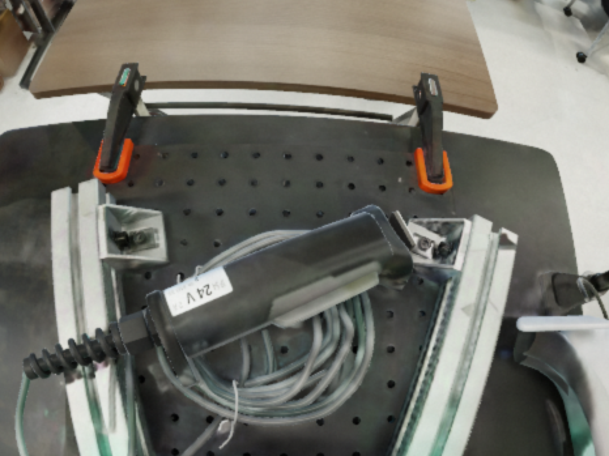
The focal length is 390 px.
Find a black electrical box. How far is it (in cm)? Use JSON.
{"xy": [319, 272], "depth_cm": 22.5}
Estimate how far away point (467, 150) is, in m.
0.334
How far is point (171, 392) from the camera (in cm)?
25.1
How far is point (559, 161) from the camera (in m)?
1.294
